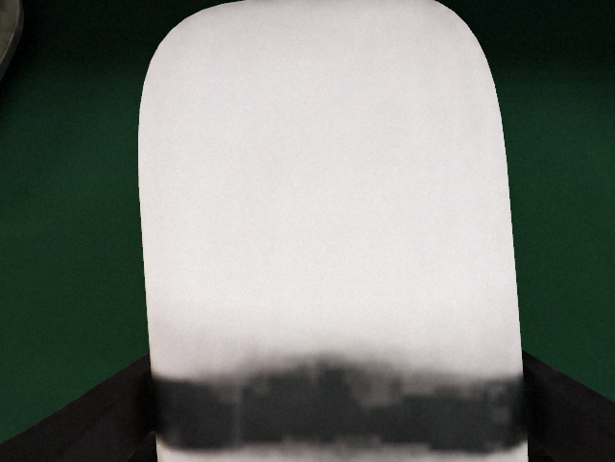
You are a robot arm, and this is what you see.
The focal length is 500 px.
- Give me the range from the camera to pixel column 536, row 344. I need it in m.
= 0.159
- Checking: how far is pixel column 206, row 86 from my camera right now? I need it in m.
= 0.066
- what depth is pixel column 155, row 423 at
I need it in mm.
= 74
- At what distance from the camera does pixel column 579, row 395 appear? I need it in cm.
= 6.5
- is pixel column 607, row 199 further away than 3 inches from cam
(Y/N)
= Y
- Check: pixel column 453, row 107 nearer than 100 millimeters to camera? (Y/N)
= Y
